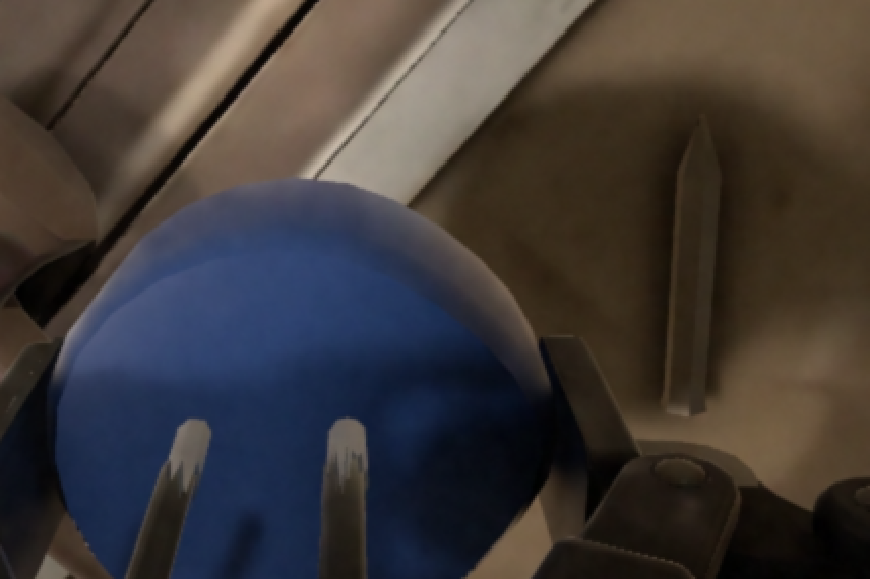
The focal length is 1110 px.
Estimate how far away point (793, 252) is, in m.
0.24
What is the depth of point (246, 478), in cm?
13.6
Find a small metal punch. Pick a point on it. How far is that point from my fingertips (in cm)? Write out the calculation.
Where the fingertips would meet: at (307, 387), depth ≈ 16.2 cm
Small metal punch: at (681, 352), depth ≈ 24.0 cm
Forward = object depth - fingertip depth = 24.0 - 16.2 = 7.8 cm
Right of the fingertips ≈ 7.8 cm
Down from the fingertips ≈ -0.2 cm
Straight-line distance = √(forward² + right² + down²) = √(7.8² + 7.8² + (-0.2)²) = 11.0 cm
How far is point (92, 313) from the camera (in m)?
0.13
